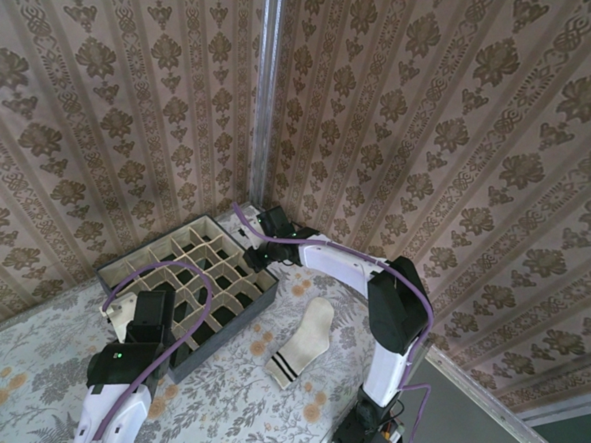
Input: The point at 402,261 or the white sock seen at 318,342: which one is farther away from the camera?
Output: The white sock seen at 318,342 is further.
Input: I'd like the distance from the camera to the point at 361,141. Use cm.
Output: 73.1 cm or so.
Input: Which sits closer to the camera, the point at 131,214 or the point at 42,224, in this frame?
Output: The point at 42,224, by the look of it.
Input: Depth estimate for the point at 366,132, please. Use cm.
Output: Depth: 71.0 cm.
